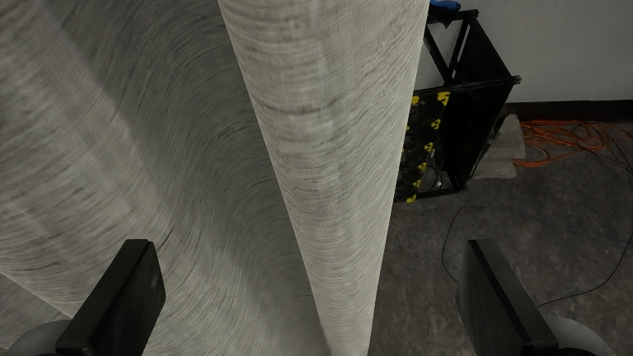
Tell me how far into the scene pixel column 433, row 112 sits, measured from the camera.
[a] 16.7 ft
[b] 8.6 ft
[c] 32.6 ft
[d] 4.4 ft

[d] 4.4 ft

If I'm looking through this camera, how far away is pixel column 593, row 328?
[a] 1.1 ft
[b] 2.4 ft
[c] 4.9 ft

[c] 4.9 ft

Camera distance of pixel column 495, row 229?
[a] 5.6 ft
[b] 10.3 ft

[a] 5.6 ft

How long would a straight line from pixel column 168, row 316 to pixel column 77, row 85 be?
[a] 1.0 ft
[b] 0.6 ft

[b] 0.6 ft

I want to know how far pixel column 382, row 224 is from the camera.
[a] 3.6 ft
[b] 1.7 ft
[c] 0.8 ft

[c] 0.8 ft

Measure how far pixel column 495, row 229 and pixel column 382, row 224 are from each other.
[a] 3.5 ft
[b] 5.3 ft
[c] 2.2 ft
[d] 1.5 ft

[b] 5.3 ft

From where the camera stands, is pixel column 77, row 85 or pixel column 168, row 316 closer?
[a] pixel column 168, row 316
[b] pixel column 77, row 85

[b] pixel column 77, row 85

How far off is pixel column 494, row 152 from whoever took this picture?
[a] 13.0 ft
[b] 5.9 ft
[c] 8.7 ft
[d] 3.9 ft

[b] 5.9 ft

